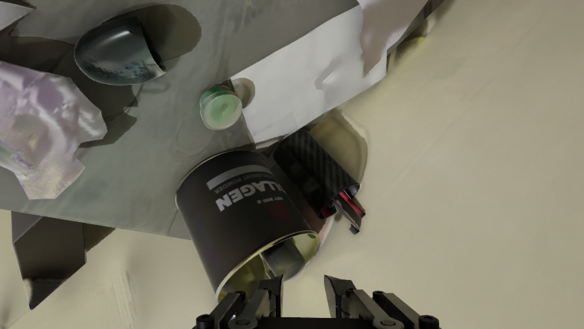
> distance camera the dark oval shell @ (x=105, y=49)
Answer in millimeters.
around 203 millimeters
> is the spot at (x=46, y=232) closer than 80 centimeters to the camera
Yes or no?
yes
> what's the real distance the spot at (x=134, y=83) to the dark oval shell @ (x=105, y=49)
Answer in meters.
around 0.032 meters
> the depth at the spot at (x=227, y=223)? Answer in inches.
around 12.7 inches
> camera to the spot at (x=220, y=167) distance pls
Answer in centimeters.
around 36.4 centimeters
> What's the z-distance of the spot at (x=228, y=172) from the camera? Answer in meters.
around 0.359 meters
